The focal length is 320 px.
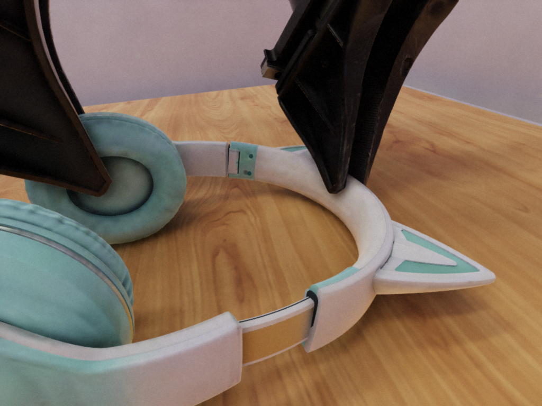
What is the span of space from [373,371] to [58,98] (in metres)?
0.181

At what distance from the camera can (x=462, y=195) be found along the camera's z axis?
0.232 meters

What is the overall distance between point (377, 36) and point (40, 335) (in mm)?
216

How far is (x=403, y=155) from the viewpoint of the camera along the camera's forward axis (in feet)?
0.991

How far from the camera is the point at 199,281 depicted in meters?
0.175

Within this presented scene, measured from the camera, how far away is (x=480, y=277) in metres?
0.128

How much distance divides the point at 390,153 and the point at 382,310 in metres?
0.200

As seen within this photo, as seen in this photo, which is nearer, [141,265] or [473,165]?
[141,265]

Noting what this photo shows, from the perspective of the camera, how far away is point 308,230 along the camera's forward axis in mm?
209

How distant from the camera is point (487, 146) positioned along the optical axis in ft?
1.001

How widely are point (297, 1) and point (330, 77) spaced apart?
5.6cm

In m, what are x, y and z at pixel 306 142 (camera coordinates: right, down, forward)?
(0.024, -0.041, 0.214)

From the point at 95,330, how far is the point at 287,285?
0.096 metres

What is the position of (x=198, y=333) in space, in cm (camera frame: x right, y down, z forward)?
(-2.0, 3.7, 9.0)

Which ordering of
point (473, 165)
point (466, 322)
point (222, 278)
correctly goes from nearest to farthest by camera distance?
point (466, 322), point (222, 278), point (473, 165)

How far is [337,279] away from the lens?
0.113m

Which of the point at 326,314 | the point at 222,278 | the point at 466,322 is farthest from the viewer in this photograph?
the point at 222,278

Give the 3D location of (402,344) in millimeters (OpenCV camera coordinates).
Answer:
(54, 59, 132)

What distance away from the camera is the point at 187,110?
1.758ft

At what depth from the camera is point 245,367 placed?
129mm

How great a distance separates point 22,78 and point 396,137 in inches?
12.56

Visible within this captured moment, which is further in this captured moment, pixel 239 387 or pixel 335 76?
pixel 335 76

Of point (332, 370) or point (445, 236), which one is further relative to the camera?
point (445, 236)
